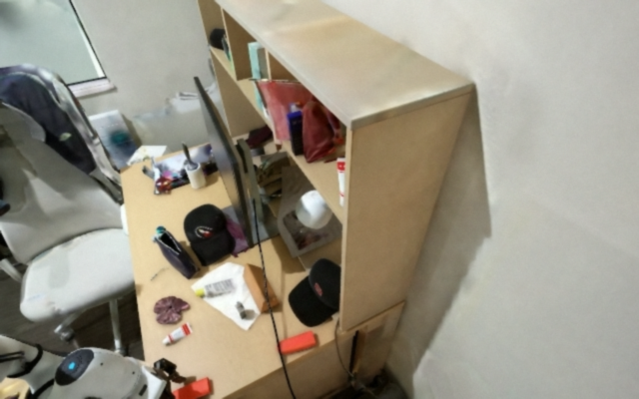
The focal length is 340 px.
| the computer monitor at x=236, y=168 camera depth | 33.3 inches |
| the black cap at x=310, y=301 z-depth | 43.6 inches |
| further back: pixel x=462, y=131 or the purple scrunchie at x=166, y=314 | the purple scrunchie at x=166, y=314 |
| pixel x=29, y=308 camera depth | 57.8 inches |
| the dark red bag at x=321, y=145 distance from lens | 33.4 inches |
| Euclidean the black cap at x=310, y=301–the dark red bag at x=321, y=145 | 21.4 inches |
